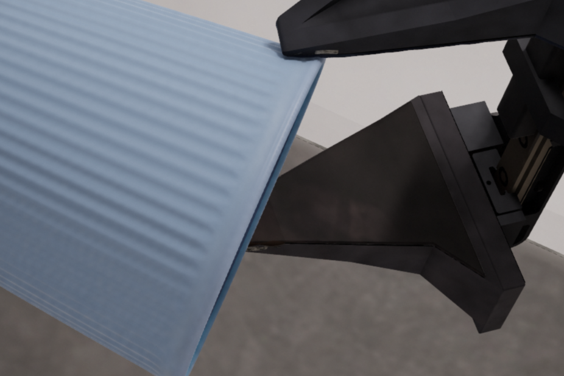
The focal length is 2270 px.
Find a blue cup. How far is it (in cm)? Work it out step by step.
Location: (172, 129)
Edge pixels: (46, 313), (146, 1)
Size in pixels = sqrt((146 - 46)^2 + (313 - 1)^2) = 328 px
Real size: about 7.2 cm
Distance = focal length * real size / size in pixels = 2270 * 7.2 / 328 = 49.8 cm
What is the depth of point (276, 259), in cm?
78.2
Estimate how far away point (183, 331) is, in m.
0.48
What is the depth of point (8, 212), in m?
0.49
